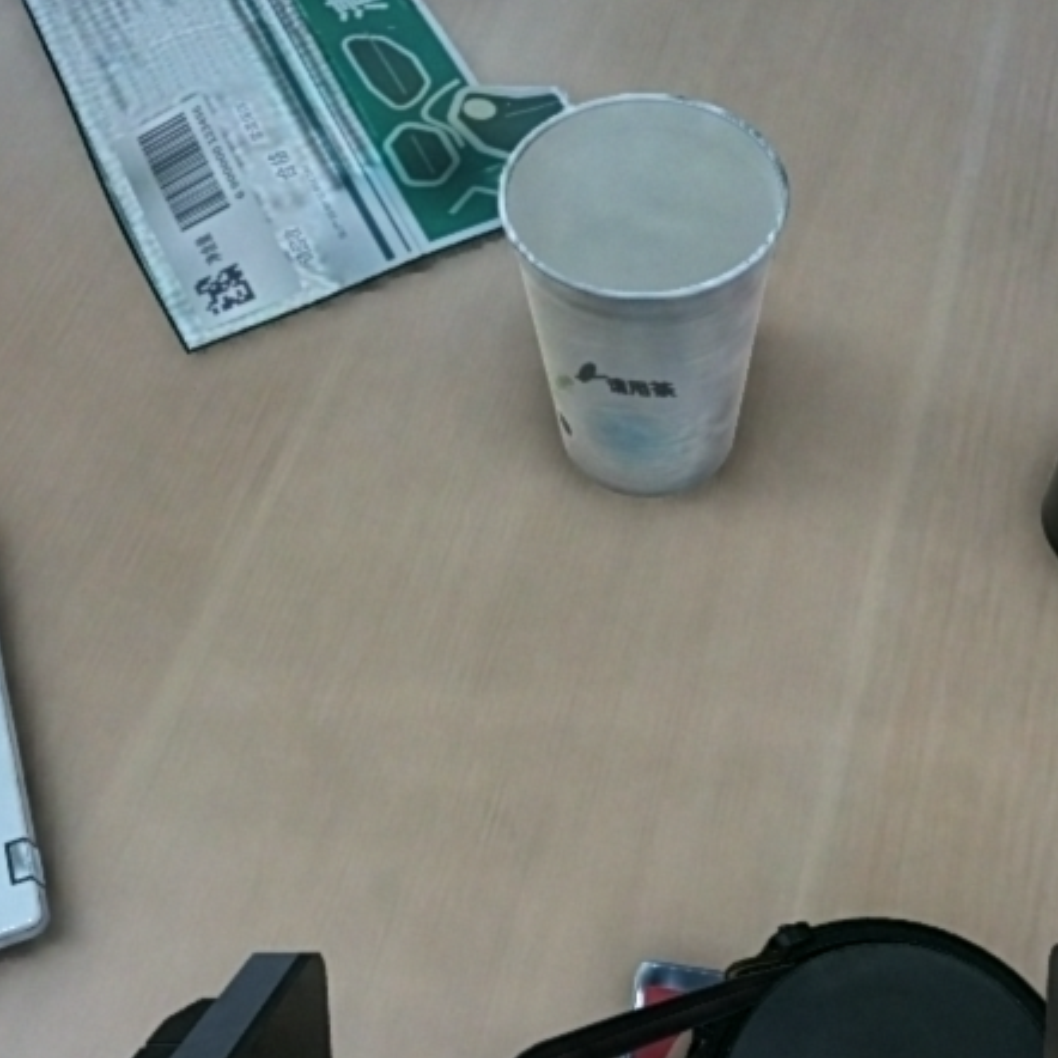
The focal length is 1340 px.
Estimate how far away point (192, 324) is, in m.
0.437
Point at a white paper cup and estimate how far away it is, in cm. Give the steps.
Location: (642, 384)
Endpoints: (614, 96), (719, 466)
Size in the image = √((719 - 614)² + (466 - 96)²) = 385 px
Actual size ≈ 10.7 cm
Depth = focal length × actual size / size in the image = 1340 × 10.7 / 385 = 37.2 cm
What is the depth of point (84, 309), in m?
0.444
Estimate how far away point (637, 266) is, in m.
0.399
